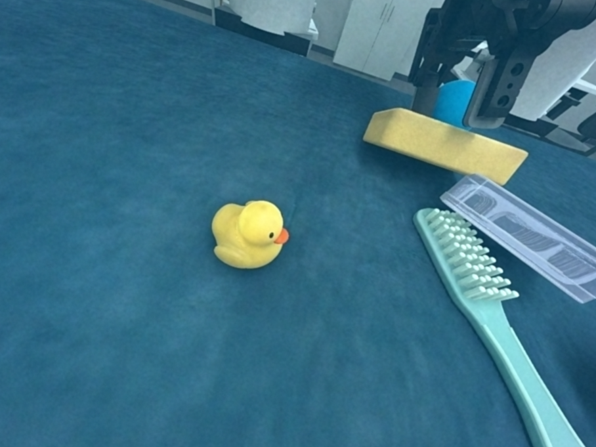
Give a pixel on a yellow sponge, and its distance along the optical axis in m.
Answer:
(395,126), 0.153 m

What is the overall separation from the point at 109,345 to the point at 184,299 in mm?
29

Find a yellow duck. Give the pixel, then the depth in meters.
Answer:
(245, 226), 0.085 meters

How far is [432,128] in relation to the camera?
15.2 centimetres

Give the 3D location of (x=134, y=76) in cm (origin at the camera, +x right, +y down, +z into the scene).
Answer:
(-16.1, -14.6, 18.5)

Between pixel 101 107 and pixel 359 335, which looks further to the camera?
pixel 101 107

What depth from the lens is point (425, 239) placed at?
149 millimetres

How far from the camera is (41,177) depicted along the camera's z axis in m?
0.106

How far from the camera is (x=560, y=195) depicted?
0.260 m

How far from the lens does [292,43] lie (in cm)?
34.5

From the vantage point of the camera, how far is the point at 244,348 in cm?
8.7

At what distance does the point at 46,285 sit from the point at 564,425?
0.776 feet

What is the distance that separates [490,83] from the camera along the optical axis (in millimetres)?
126

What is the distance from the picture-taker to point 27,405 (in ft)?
0.208

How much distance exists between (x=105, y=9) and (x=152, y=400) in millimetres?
471

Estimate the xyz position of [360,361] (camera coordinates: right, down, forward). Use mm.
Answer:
(29, 64, 96)

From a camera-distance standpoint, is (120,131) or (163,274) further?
(120,131)

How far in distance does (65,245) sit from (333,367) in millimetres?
138

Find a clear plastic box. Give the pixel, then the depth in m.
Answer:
(529, 233), 0.124 m

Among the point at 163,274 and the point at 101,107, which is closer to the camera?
the point at 163,274
